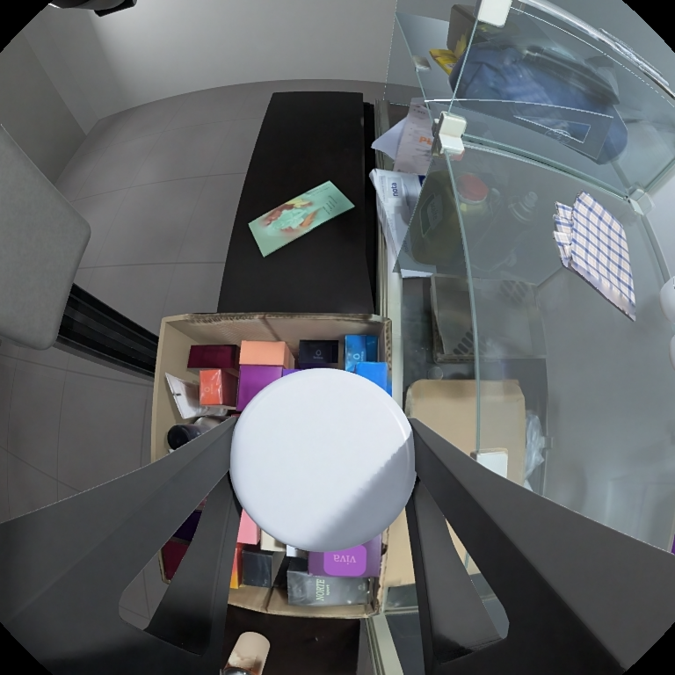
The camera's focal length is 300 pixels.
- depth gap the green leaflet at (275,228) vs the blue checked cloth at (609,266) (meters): 0.345
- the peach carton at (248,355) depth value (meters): 0.373
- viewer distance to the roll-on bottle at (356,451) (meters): 0.066
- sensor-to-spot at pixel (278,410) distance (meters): 0.070
